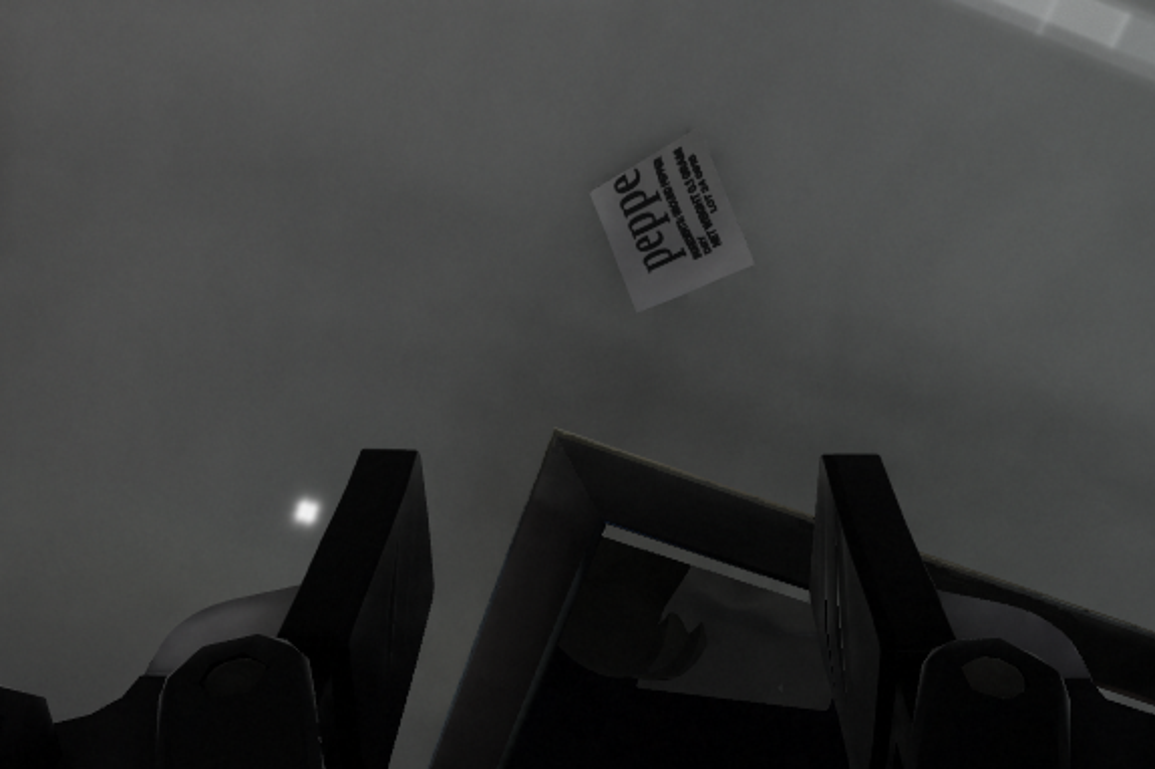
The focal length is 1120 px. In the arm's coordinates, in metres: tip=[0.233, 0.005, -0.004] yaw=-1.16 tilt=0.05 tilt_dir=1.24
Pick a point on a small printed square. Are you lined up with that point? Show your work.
Small printed square: at (675, 222)
Spot straight below the gripper: (649, 270)
Gap right in the image ≈ 0.005 m
Gap up in the image ≈ 0.011 m
Image right, in the arm's axes = (cos(yaw), sin(yaw)) = (cos(-1.16), sin(-1.16)) = (0.399, -0.917)
Image up, in the arm's axes = (-sin(yaw), cos(yaw)) = (0.917, 0.399)
Move = gap right × image right + gap up × image up = 0.005 × (0.399, -0.917) + 0.011 × (0.917, 0.399) = (0.012, 0.000) m
New position = tip + move = (0.233, 0.005) + (0.012, 0.000) = (0.245, 0.005) m
Length of the move = √(0.012² + 0.000²) = 0.012 m
Lined up (within 0.02 m)? 0.012 < 0.02, so yes
